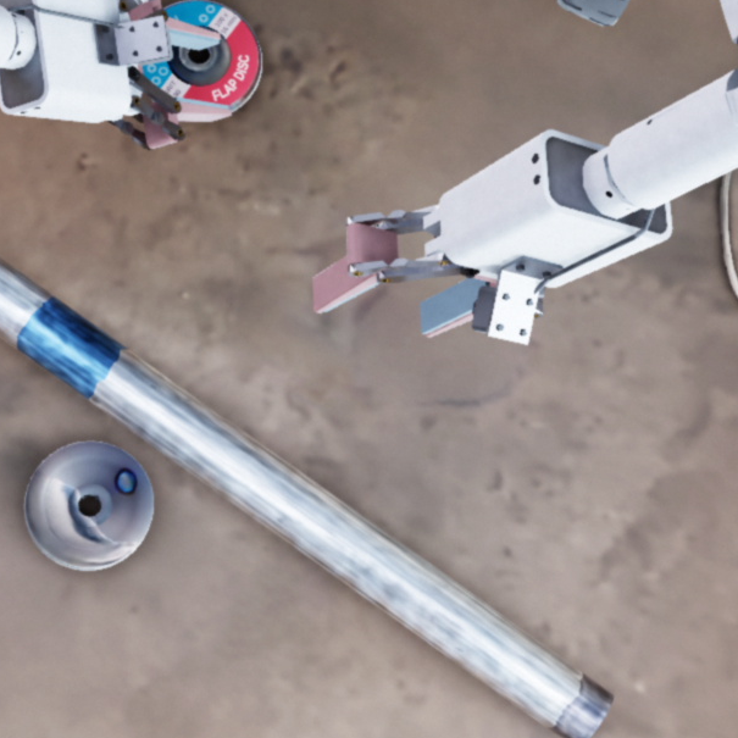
The estimated depth of the silver disc at pixel (72, 536) from the camera is one hundred twenty-three centimetres.
From the lens, the steel pipe at pixel (462, 636) is about one hundred twenty-two centimetres away.
The scene depth at the point at (77, 544) is one hundred twenty-three centimetres.
The scene depth at the point at (356, 40) is one hundred thirty-six centimetres.
The point at (305, 656) is at a depth of one hundred twenty-five centimetres.
From the lens, the point at (573, 71) is about one hundred thirty-seven centimetres away.
From the viewpoint of this photo, the point at (318, 338) is one hundred thirty centimetres away.
